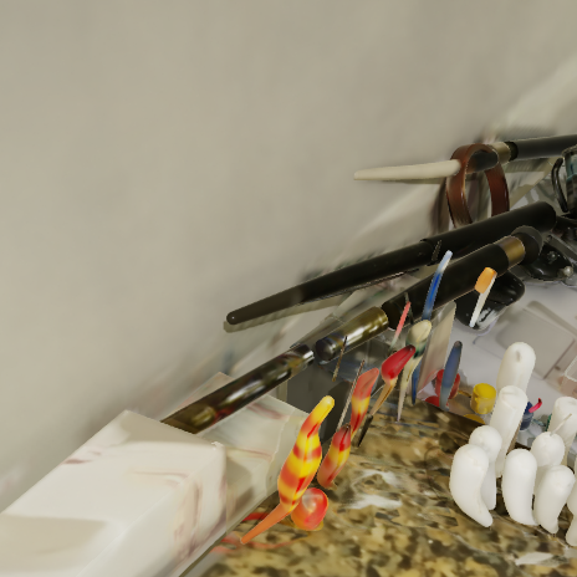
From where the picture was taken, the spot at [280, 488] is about 0.513 m away.
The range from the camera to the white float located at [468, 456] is 0.525 m.
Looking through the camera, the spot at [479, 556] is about 0.556 m away.
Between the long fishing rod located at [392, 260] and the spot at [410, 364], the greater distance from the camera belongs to the long fishing rod located at [392, 260].
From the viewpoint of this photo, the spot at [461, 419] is 0.648 m away.
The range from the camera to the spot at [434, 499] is 0.589 m.
